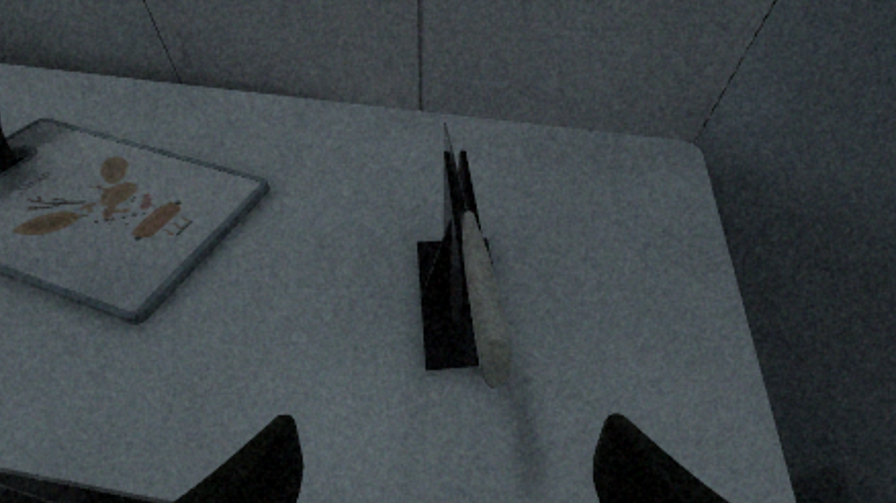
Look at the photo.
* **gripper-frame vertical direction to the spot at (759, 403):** down
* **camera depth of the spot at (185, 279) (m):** 0.46
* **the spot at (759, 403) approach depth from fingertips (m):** 0.23
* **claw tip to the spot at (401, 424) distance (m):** 0.26
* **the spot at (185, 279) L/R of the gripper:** left
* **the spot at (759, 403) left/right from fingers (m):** 0.27 to the right
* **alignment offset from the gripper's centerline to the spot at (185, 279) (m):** 0.28 to the left and 0.06 down
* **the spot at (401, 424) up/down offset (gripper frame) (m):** 0.15 down
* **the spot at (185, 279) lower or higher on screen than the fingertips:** higher
